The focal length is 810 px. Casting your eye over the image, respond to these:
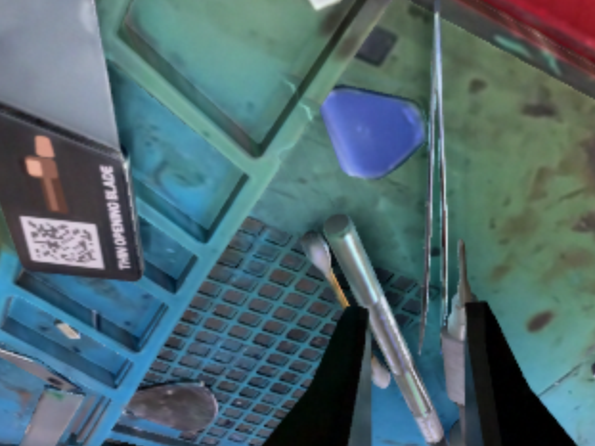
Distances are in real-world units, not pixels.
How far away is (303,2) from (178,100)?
37mm

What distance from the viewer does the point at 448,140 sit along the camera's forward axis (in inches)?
7.66

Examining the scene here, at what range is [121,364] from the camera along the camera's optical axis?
279 mm

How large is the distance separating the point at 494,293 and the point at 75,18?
5.38 inches

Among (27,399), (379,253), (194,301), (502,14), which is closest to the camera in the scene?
(502,14)

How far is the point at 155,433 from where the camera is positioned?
312 mm

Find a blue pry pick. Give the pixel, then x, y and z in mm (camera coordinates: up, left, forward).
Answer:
(358, 125), at (23, -15, 192)

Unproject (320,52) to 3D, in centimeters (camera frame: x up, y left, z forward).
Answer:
(3.8, -0.5, 18.0)

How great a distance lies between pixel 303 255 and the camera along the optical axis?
0.231 metres

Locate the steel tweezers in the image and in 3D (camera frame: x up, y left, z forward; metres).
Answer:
(442, 167), at (0.013, -0.034, 0.189)

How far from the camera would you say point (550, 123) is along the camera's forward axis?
0.187 meters

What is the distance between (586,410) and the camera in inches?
11.05

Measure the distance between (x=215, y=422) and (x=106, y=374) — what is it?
0.045 meters

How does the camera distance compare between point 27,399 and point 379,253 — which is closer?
point 379,253

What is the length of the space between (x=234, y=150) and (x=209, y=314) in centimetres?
7.4

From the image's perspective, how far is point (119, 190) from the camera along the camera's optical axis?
203 millimetres

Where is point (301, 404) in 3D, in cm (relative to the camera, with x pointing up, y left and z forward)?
(-3.0, -0.1, 13.7)

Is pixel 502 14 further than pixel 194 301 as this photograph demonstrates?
No

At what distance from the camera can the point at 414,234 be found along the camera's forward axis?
0.220m
